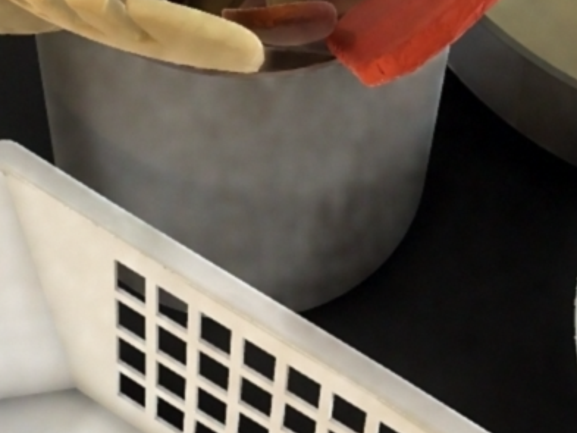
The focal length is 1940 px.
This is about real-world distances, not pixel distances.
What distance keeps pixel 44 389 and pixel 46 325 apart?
33 mm

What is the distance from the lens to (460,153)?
2.191 feet

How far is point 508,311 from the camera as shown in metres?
0.640

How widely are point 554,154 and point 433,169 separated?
0.042 m

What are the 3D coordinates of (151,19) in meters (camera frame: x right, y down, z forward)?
(-0.027, -0.039, 0.384)

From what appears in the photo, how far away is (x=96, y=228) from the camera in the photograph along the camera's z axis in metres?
0.527

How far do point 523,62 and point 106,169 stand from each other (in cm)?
13.5

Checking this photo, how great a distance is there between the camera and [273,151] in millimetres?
535

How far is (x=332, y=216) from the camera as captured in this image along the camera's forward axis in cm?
58.2

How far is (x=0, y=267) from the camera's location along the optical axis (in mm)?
566

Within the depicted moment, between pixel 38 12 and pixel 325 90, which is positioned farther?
pixel 325 90

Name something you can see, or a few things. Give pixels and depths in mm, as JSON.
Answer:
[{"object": "red spatula", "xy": [391, 15], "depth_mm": 471}]

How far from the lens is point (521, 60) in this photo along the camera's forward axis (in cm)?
60.4

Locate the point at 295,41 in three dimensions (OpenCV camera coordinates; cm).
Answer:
(0.2, -4.3, 47.7)

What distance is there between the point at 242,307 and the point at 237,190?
5.1 cm

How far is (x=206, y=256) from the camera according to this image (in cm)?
59.2
